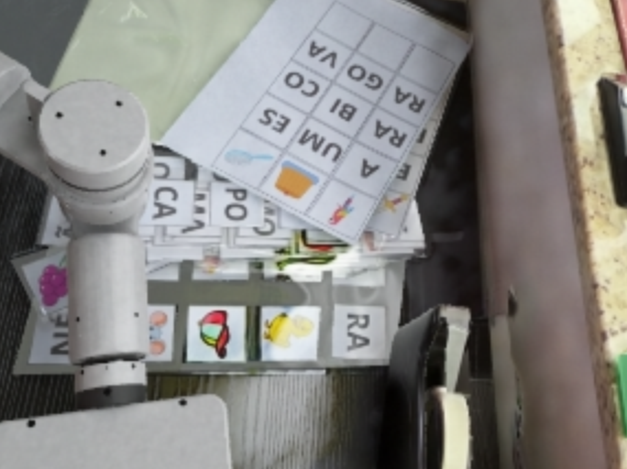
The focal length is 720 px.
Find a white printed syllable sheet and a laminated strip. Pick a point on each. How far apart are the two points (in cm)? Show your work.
White printed syllable sheet: pixel (353, 102), depth ≈ 75.1 cm
Laminated strip: pixel (324, 307), depth ≈ 65.2 cm
Difference in the image plane ≈ 20.1 cm
Depth difference = 75.1 - 65.2 = 9.9 cm
Distance = √(difference in the image plane² + depth difference²) = √(20.1² + 9.9²) = 22.4 cm
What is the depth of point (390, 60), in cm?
78.8
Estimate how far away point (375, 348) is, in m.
0.644
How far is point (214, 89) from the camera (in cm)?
72.2
